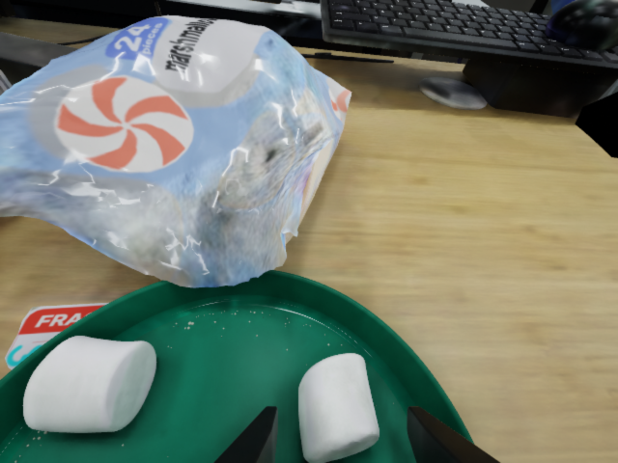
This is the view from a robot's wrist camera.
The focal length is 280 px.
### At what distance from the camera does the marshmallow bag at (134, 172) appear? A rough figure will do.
Roughly 13 centimeters.

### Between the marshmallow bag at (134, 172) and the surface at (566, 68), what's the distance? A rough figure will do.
Roughly 40 centimeters.

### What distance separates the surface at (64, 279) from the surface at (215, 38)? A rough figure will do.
Roughly 15 centimeters.

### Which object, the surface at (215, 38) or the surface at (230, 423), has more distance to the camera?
The surface at (215, 38).

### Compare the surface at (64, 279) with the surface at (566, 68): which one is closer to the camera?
The surface at (64, 279).

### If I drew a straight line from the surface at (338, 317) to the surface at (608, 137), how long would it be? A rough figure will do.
Roughly 14 centimeters.

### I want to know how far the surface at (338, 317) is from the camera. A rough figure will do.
Roughly 14 centimeters.

